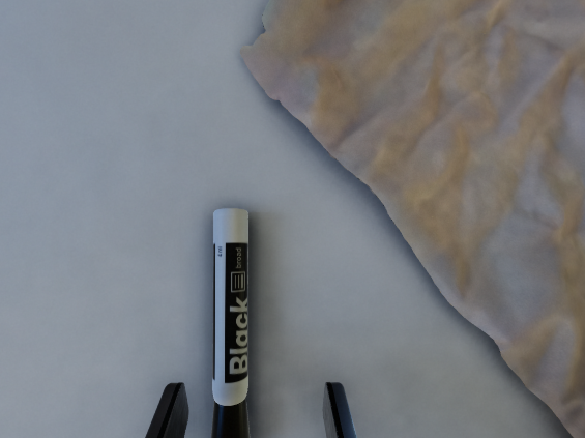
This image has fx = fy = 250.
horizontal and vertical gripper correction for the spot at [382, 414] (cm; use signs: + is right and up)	(6, -4)
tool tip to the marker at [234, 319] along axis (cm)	2
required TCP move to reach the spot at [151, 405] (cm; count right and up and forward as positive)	(-5, -3, 1)
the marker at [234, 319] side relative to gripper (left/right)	left
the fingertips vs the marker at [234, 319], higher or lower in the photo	lower
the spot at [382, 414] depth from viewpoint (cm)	13
